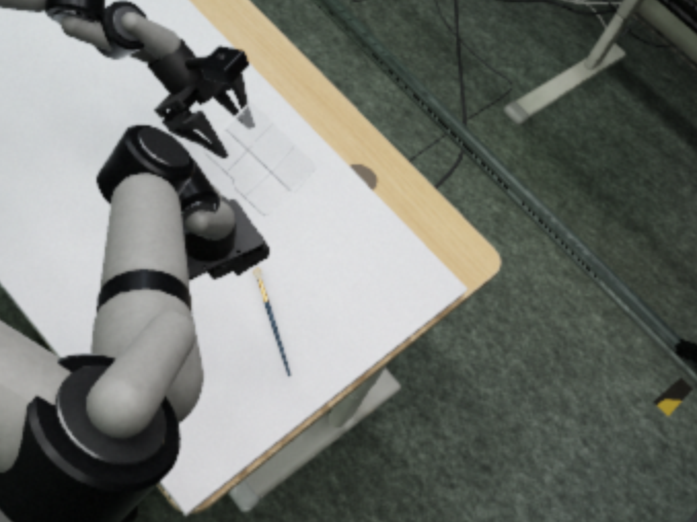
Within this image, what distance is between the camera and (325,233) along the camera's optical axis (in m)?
1.100

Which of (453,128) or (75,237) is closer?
(75,237)

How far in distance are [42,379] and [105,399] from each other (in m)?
0.037

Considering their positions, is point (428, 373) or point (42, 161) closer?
point (42, 161)

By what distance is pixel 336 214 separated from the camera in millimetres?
1119

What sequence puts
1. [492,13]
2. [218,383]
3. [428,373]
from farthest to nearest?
[492,13]
[428,373]
[218,383]

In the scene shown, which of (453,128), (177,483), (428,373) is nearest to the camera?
(177,483)

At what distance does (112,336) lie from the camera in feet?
1.560

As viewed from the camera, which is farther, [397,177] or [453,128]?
[453,128]

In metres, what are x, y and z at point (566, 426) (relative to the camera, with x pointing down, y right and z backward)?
(0.384, 0.505, -1.726)

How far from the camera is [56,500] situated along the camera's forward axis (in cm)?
38.6

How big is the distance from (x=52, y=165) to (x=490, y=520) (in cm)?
111.7

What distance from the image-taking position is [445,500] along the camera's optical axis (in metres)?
1.590

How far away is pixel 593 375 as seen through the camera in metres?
1.806

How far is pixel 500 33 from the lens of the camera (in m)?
2.327

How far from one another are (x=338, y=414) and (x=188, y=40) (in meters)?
0.762

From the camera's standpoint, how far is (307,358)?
99.9cm

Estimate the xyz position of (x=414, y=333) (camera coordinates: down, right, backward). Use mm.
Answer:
(103, 93, -1061)

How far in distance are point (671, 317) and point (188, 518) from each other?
128.9 centimetres

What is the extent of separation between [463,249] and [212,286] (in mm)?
386

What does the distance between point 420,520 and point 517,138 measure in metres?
1.105

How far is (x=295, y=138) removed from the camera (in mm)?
1173

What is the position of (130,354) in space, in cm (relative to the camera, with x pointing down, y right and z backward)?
(5.2, -12.2, -42.4)
